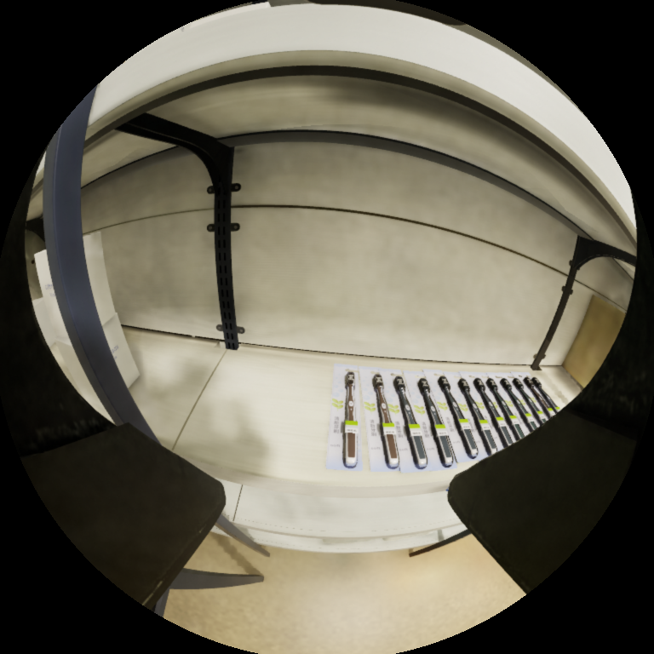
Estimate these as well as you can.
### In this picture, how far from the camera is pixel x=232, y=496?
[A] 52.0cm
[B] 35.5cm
[A]

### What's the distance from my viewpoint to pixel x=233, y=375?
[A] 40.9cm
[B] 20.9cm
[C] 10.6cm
[A]

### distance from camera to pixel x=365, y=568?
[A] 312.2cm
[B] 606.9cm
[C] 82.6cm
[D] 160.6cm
[C]

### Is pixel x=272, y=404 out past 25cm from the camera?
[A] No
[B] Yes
[B]

